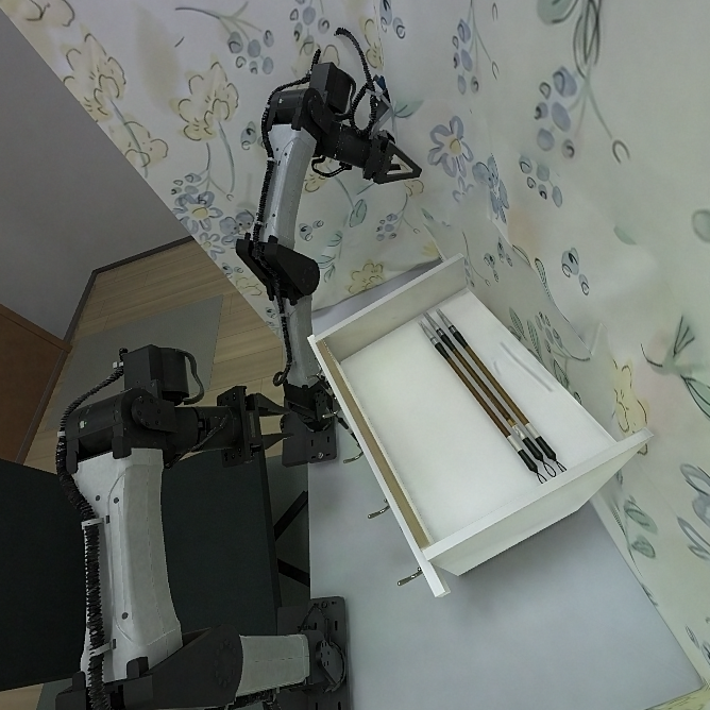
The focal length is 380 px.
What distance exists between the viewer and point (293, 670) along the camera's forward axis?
1.608 feet

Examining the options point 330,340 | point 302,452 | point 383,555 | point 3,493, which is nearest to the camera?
point 330,340

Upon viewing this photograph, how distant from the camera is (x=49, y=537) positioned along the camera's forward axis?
992mm

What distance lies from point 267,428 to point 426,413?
4.816 feet

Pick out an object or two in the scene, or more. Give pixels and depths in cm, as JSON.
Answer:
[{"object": "white box", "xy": [400, 410], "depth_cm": 51.6}, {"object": "brown calligraphy brush", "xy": [486, 407], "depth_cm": 47.3}]

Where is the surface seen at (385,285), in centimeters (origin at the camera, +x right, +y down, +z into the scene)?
(8.8, -19.8, 108.5)

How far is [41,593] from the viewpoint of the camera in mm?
922

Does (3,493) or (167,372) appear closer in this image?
(167,372)

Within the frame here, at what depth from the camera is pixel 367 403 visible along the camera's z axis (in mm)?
537

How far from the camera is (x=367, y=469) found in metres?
0.82

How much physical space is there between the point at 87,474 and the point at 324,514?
537 mm

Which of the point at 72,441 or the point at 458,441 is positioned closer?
the point at 72,441

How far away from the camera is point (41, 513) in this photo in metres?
1.00

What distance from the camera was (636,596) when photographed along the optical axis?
576 millimetres

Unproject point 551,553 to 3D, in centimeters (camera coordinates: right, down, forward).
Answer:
(33.8, 34.2, 63.8)

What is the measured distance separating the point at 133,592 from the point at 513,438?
0.41 metres

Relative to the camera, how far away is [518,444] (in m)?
0.44

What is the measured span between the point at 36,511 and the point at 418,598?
3.327 ft
